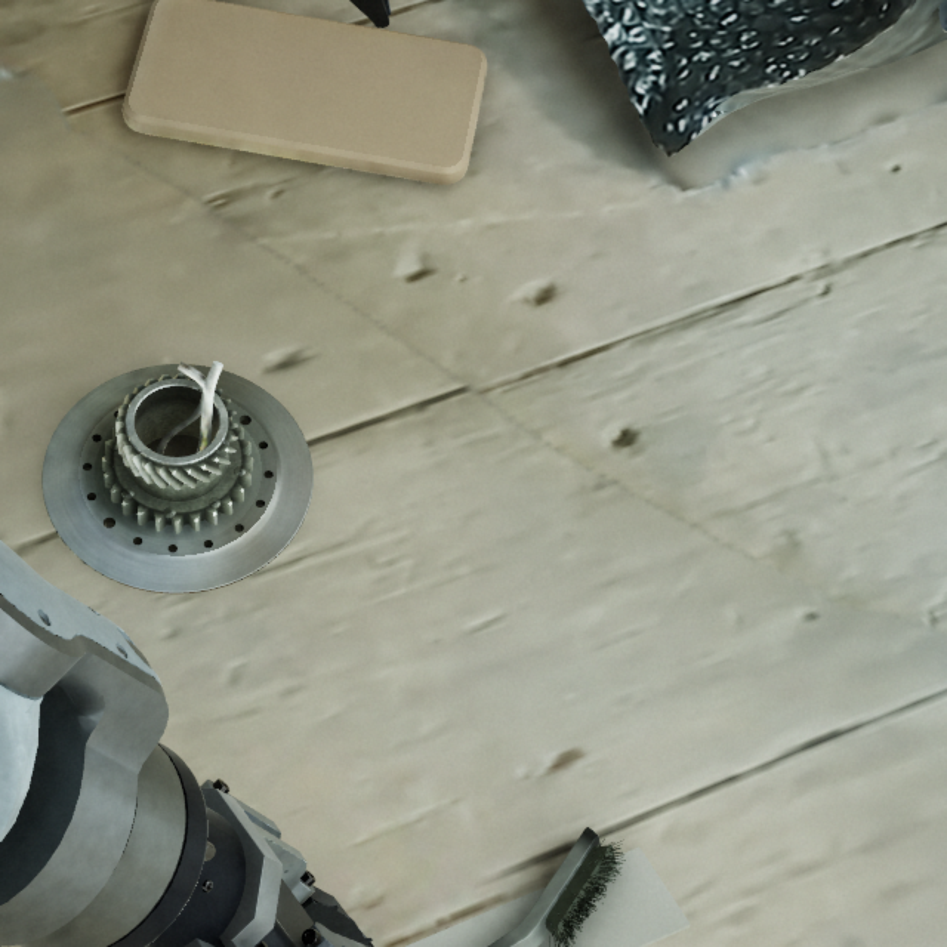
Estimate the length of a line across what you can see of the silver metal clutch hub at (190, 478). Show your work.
True size ≈ 10.9 cm
Opposite edges: (41, 478), (313, 478)
Apparent size = 313 - 41 = 272 px
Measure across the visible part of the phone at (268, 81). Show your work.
True size ≈ 15.4 cm
Opposite edges: (136, 59), (477, 118)
Apparent size = √((477 - 136)² + (118 - 59)²) = 346 px
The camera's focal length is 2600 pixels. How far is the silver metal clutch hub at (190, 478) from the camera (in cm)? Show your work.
Depth = focal length · true size / apparent size = 2600 · 10.9 / 272 = 104.2 cm
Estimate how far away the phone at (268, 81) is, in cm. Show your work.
Depth = focal length · true size / apparent size = 2600 · 15.4 / 346 = 115.7 cm
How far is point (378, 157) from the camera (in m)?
1.138
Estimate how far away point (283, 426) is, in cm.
106.9
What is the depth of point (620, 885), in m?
0.974
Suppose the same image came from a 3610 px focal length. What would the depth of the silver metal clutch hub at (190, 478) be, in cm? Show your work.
Depth = focal length · true size / apparent size = 3610 · 10.9 / 272 = 144.7 cm
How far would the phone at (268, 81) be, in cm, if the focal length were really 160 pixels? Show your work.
Depth = focal length · true size / apparent size = 160 · 15.4 / 346 = 7.1 cm
